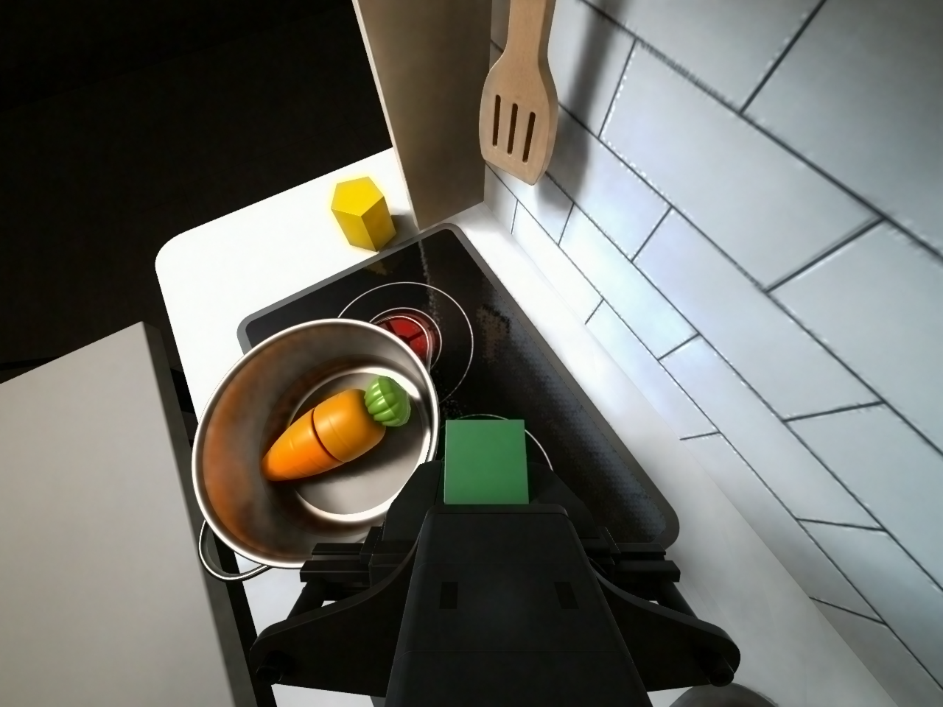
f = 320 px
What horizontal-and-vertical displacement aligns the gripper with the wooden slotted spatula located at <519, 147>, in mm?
right 19 mm / up 149 mm
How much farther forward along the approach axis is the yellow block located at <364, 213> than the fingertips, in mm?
roughly 129 mm
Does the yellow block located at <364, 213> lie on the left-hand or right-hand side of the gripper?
left
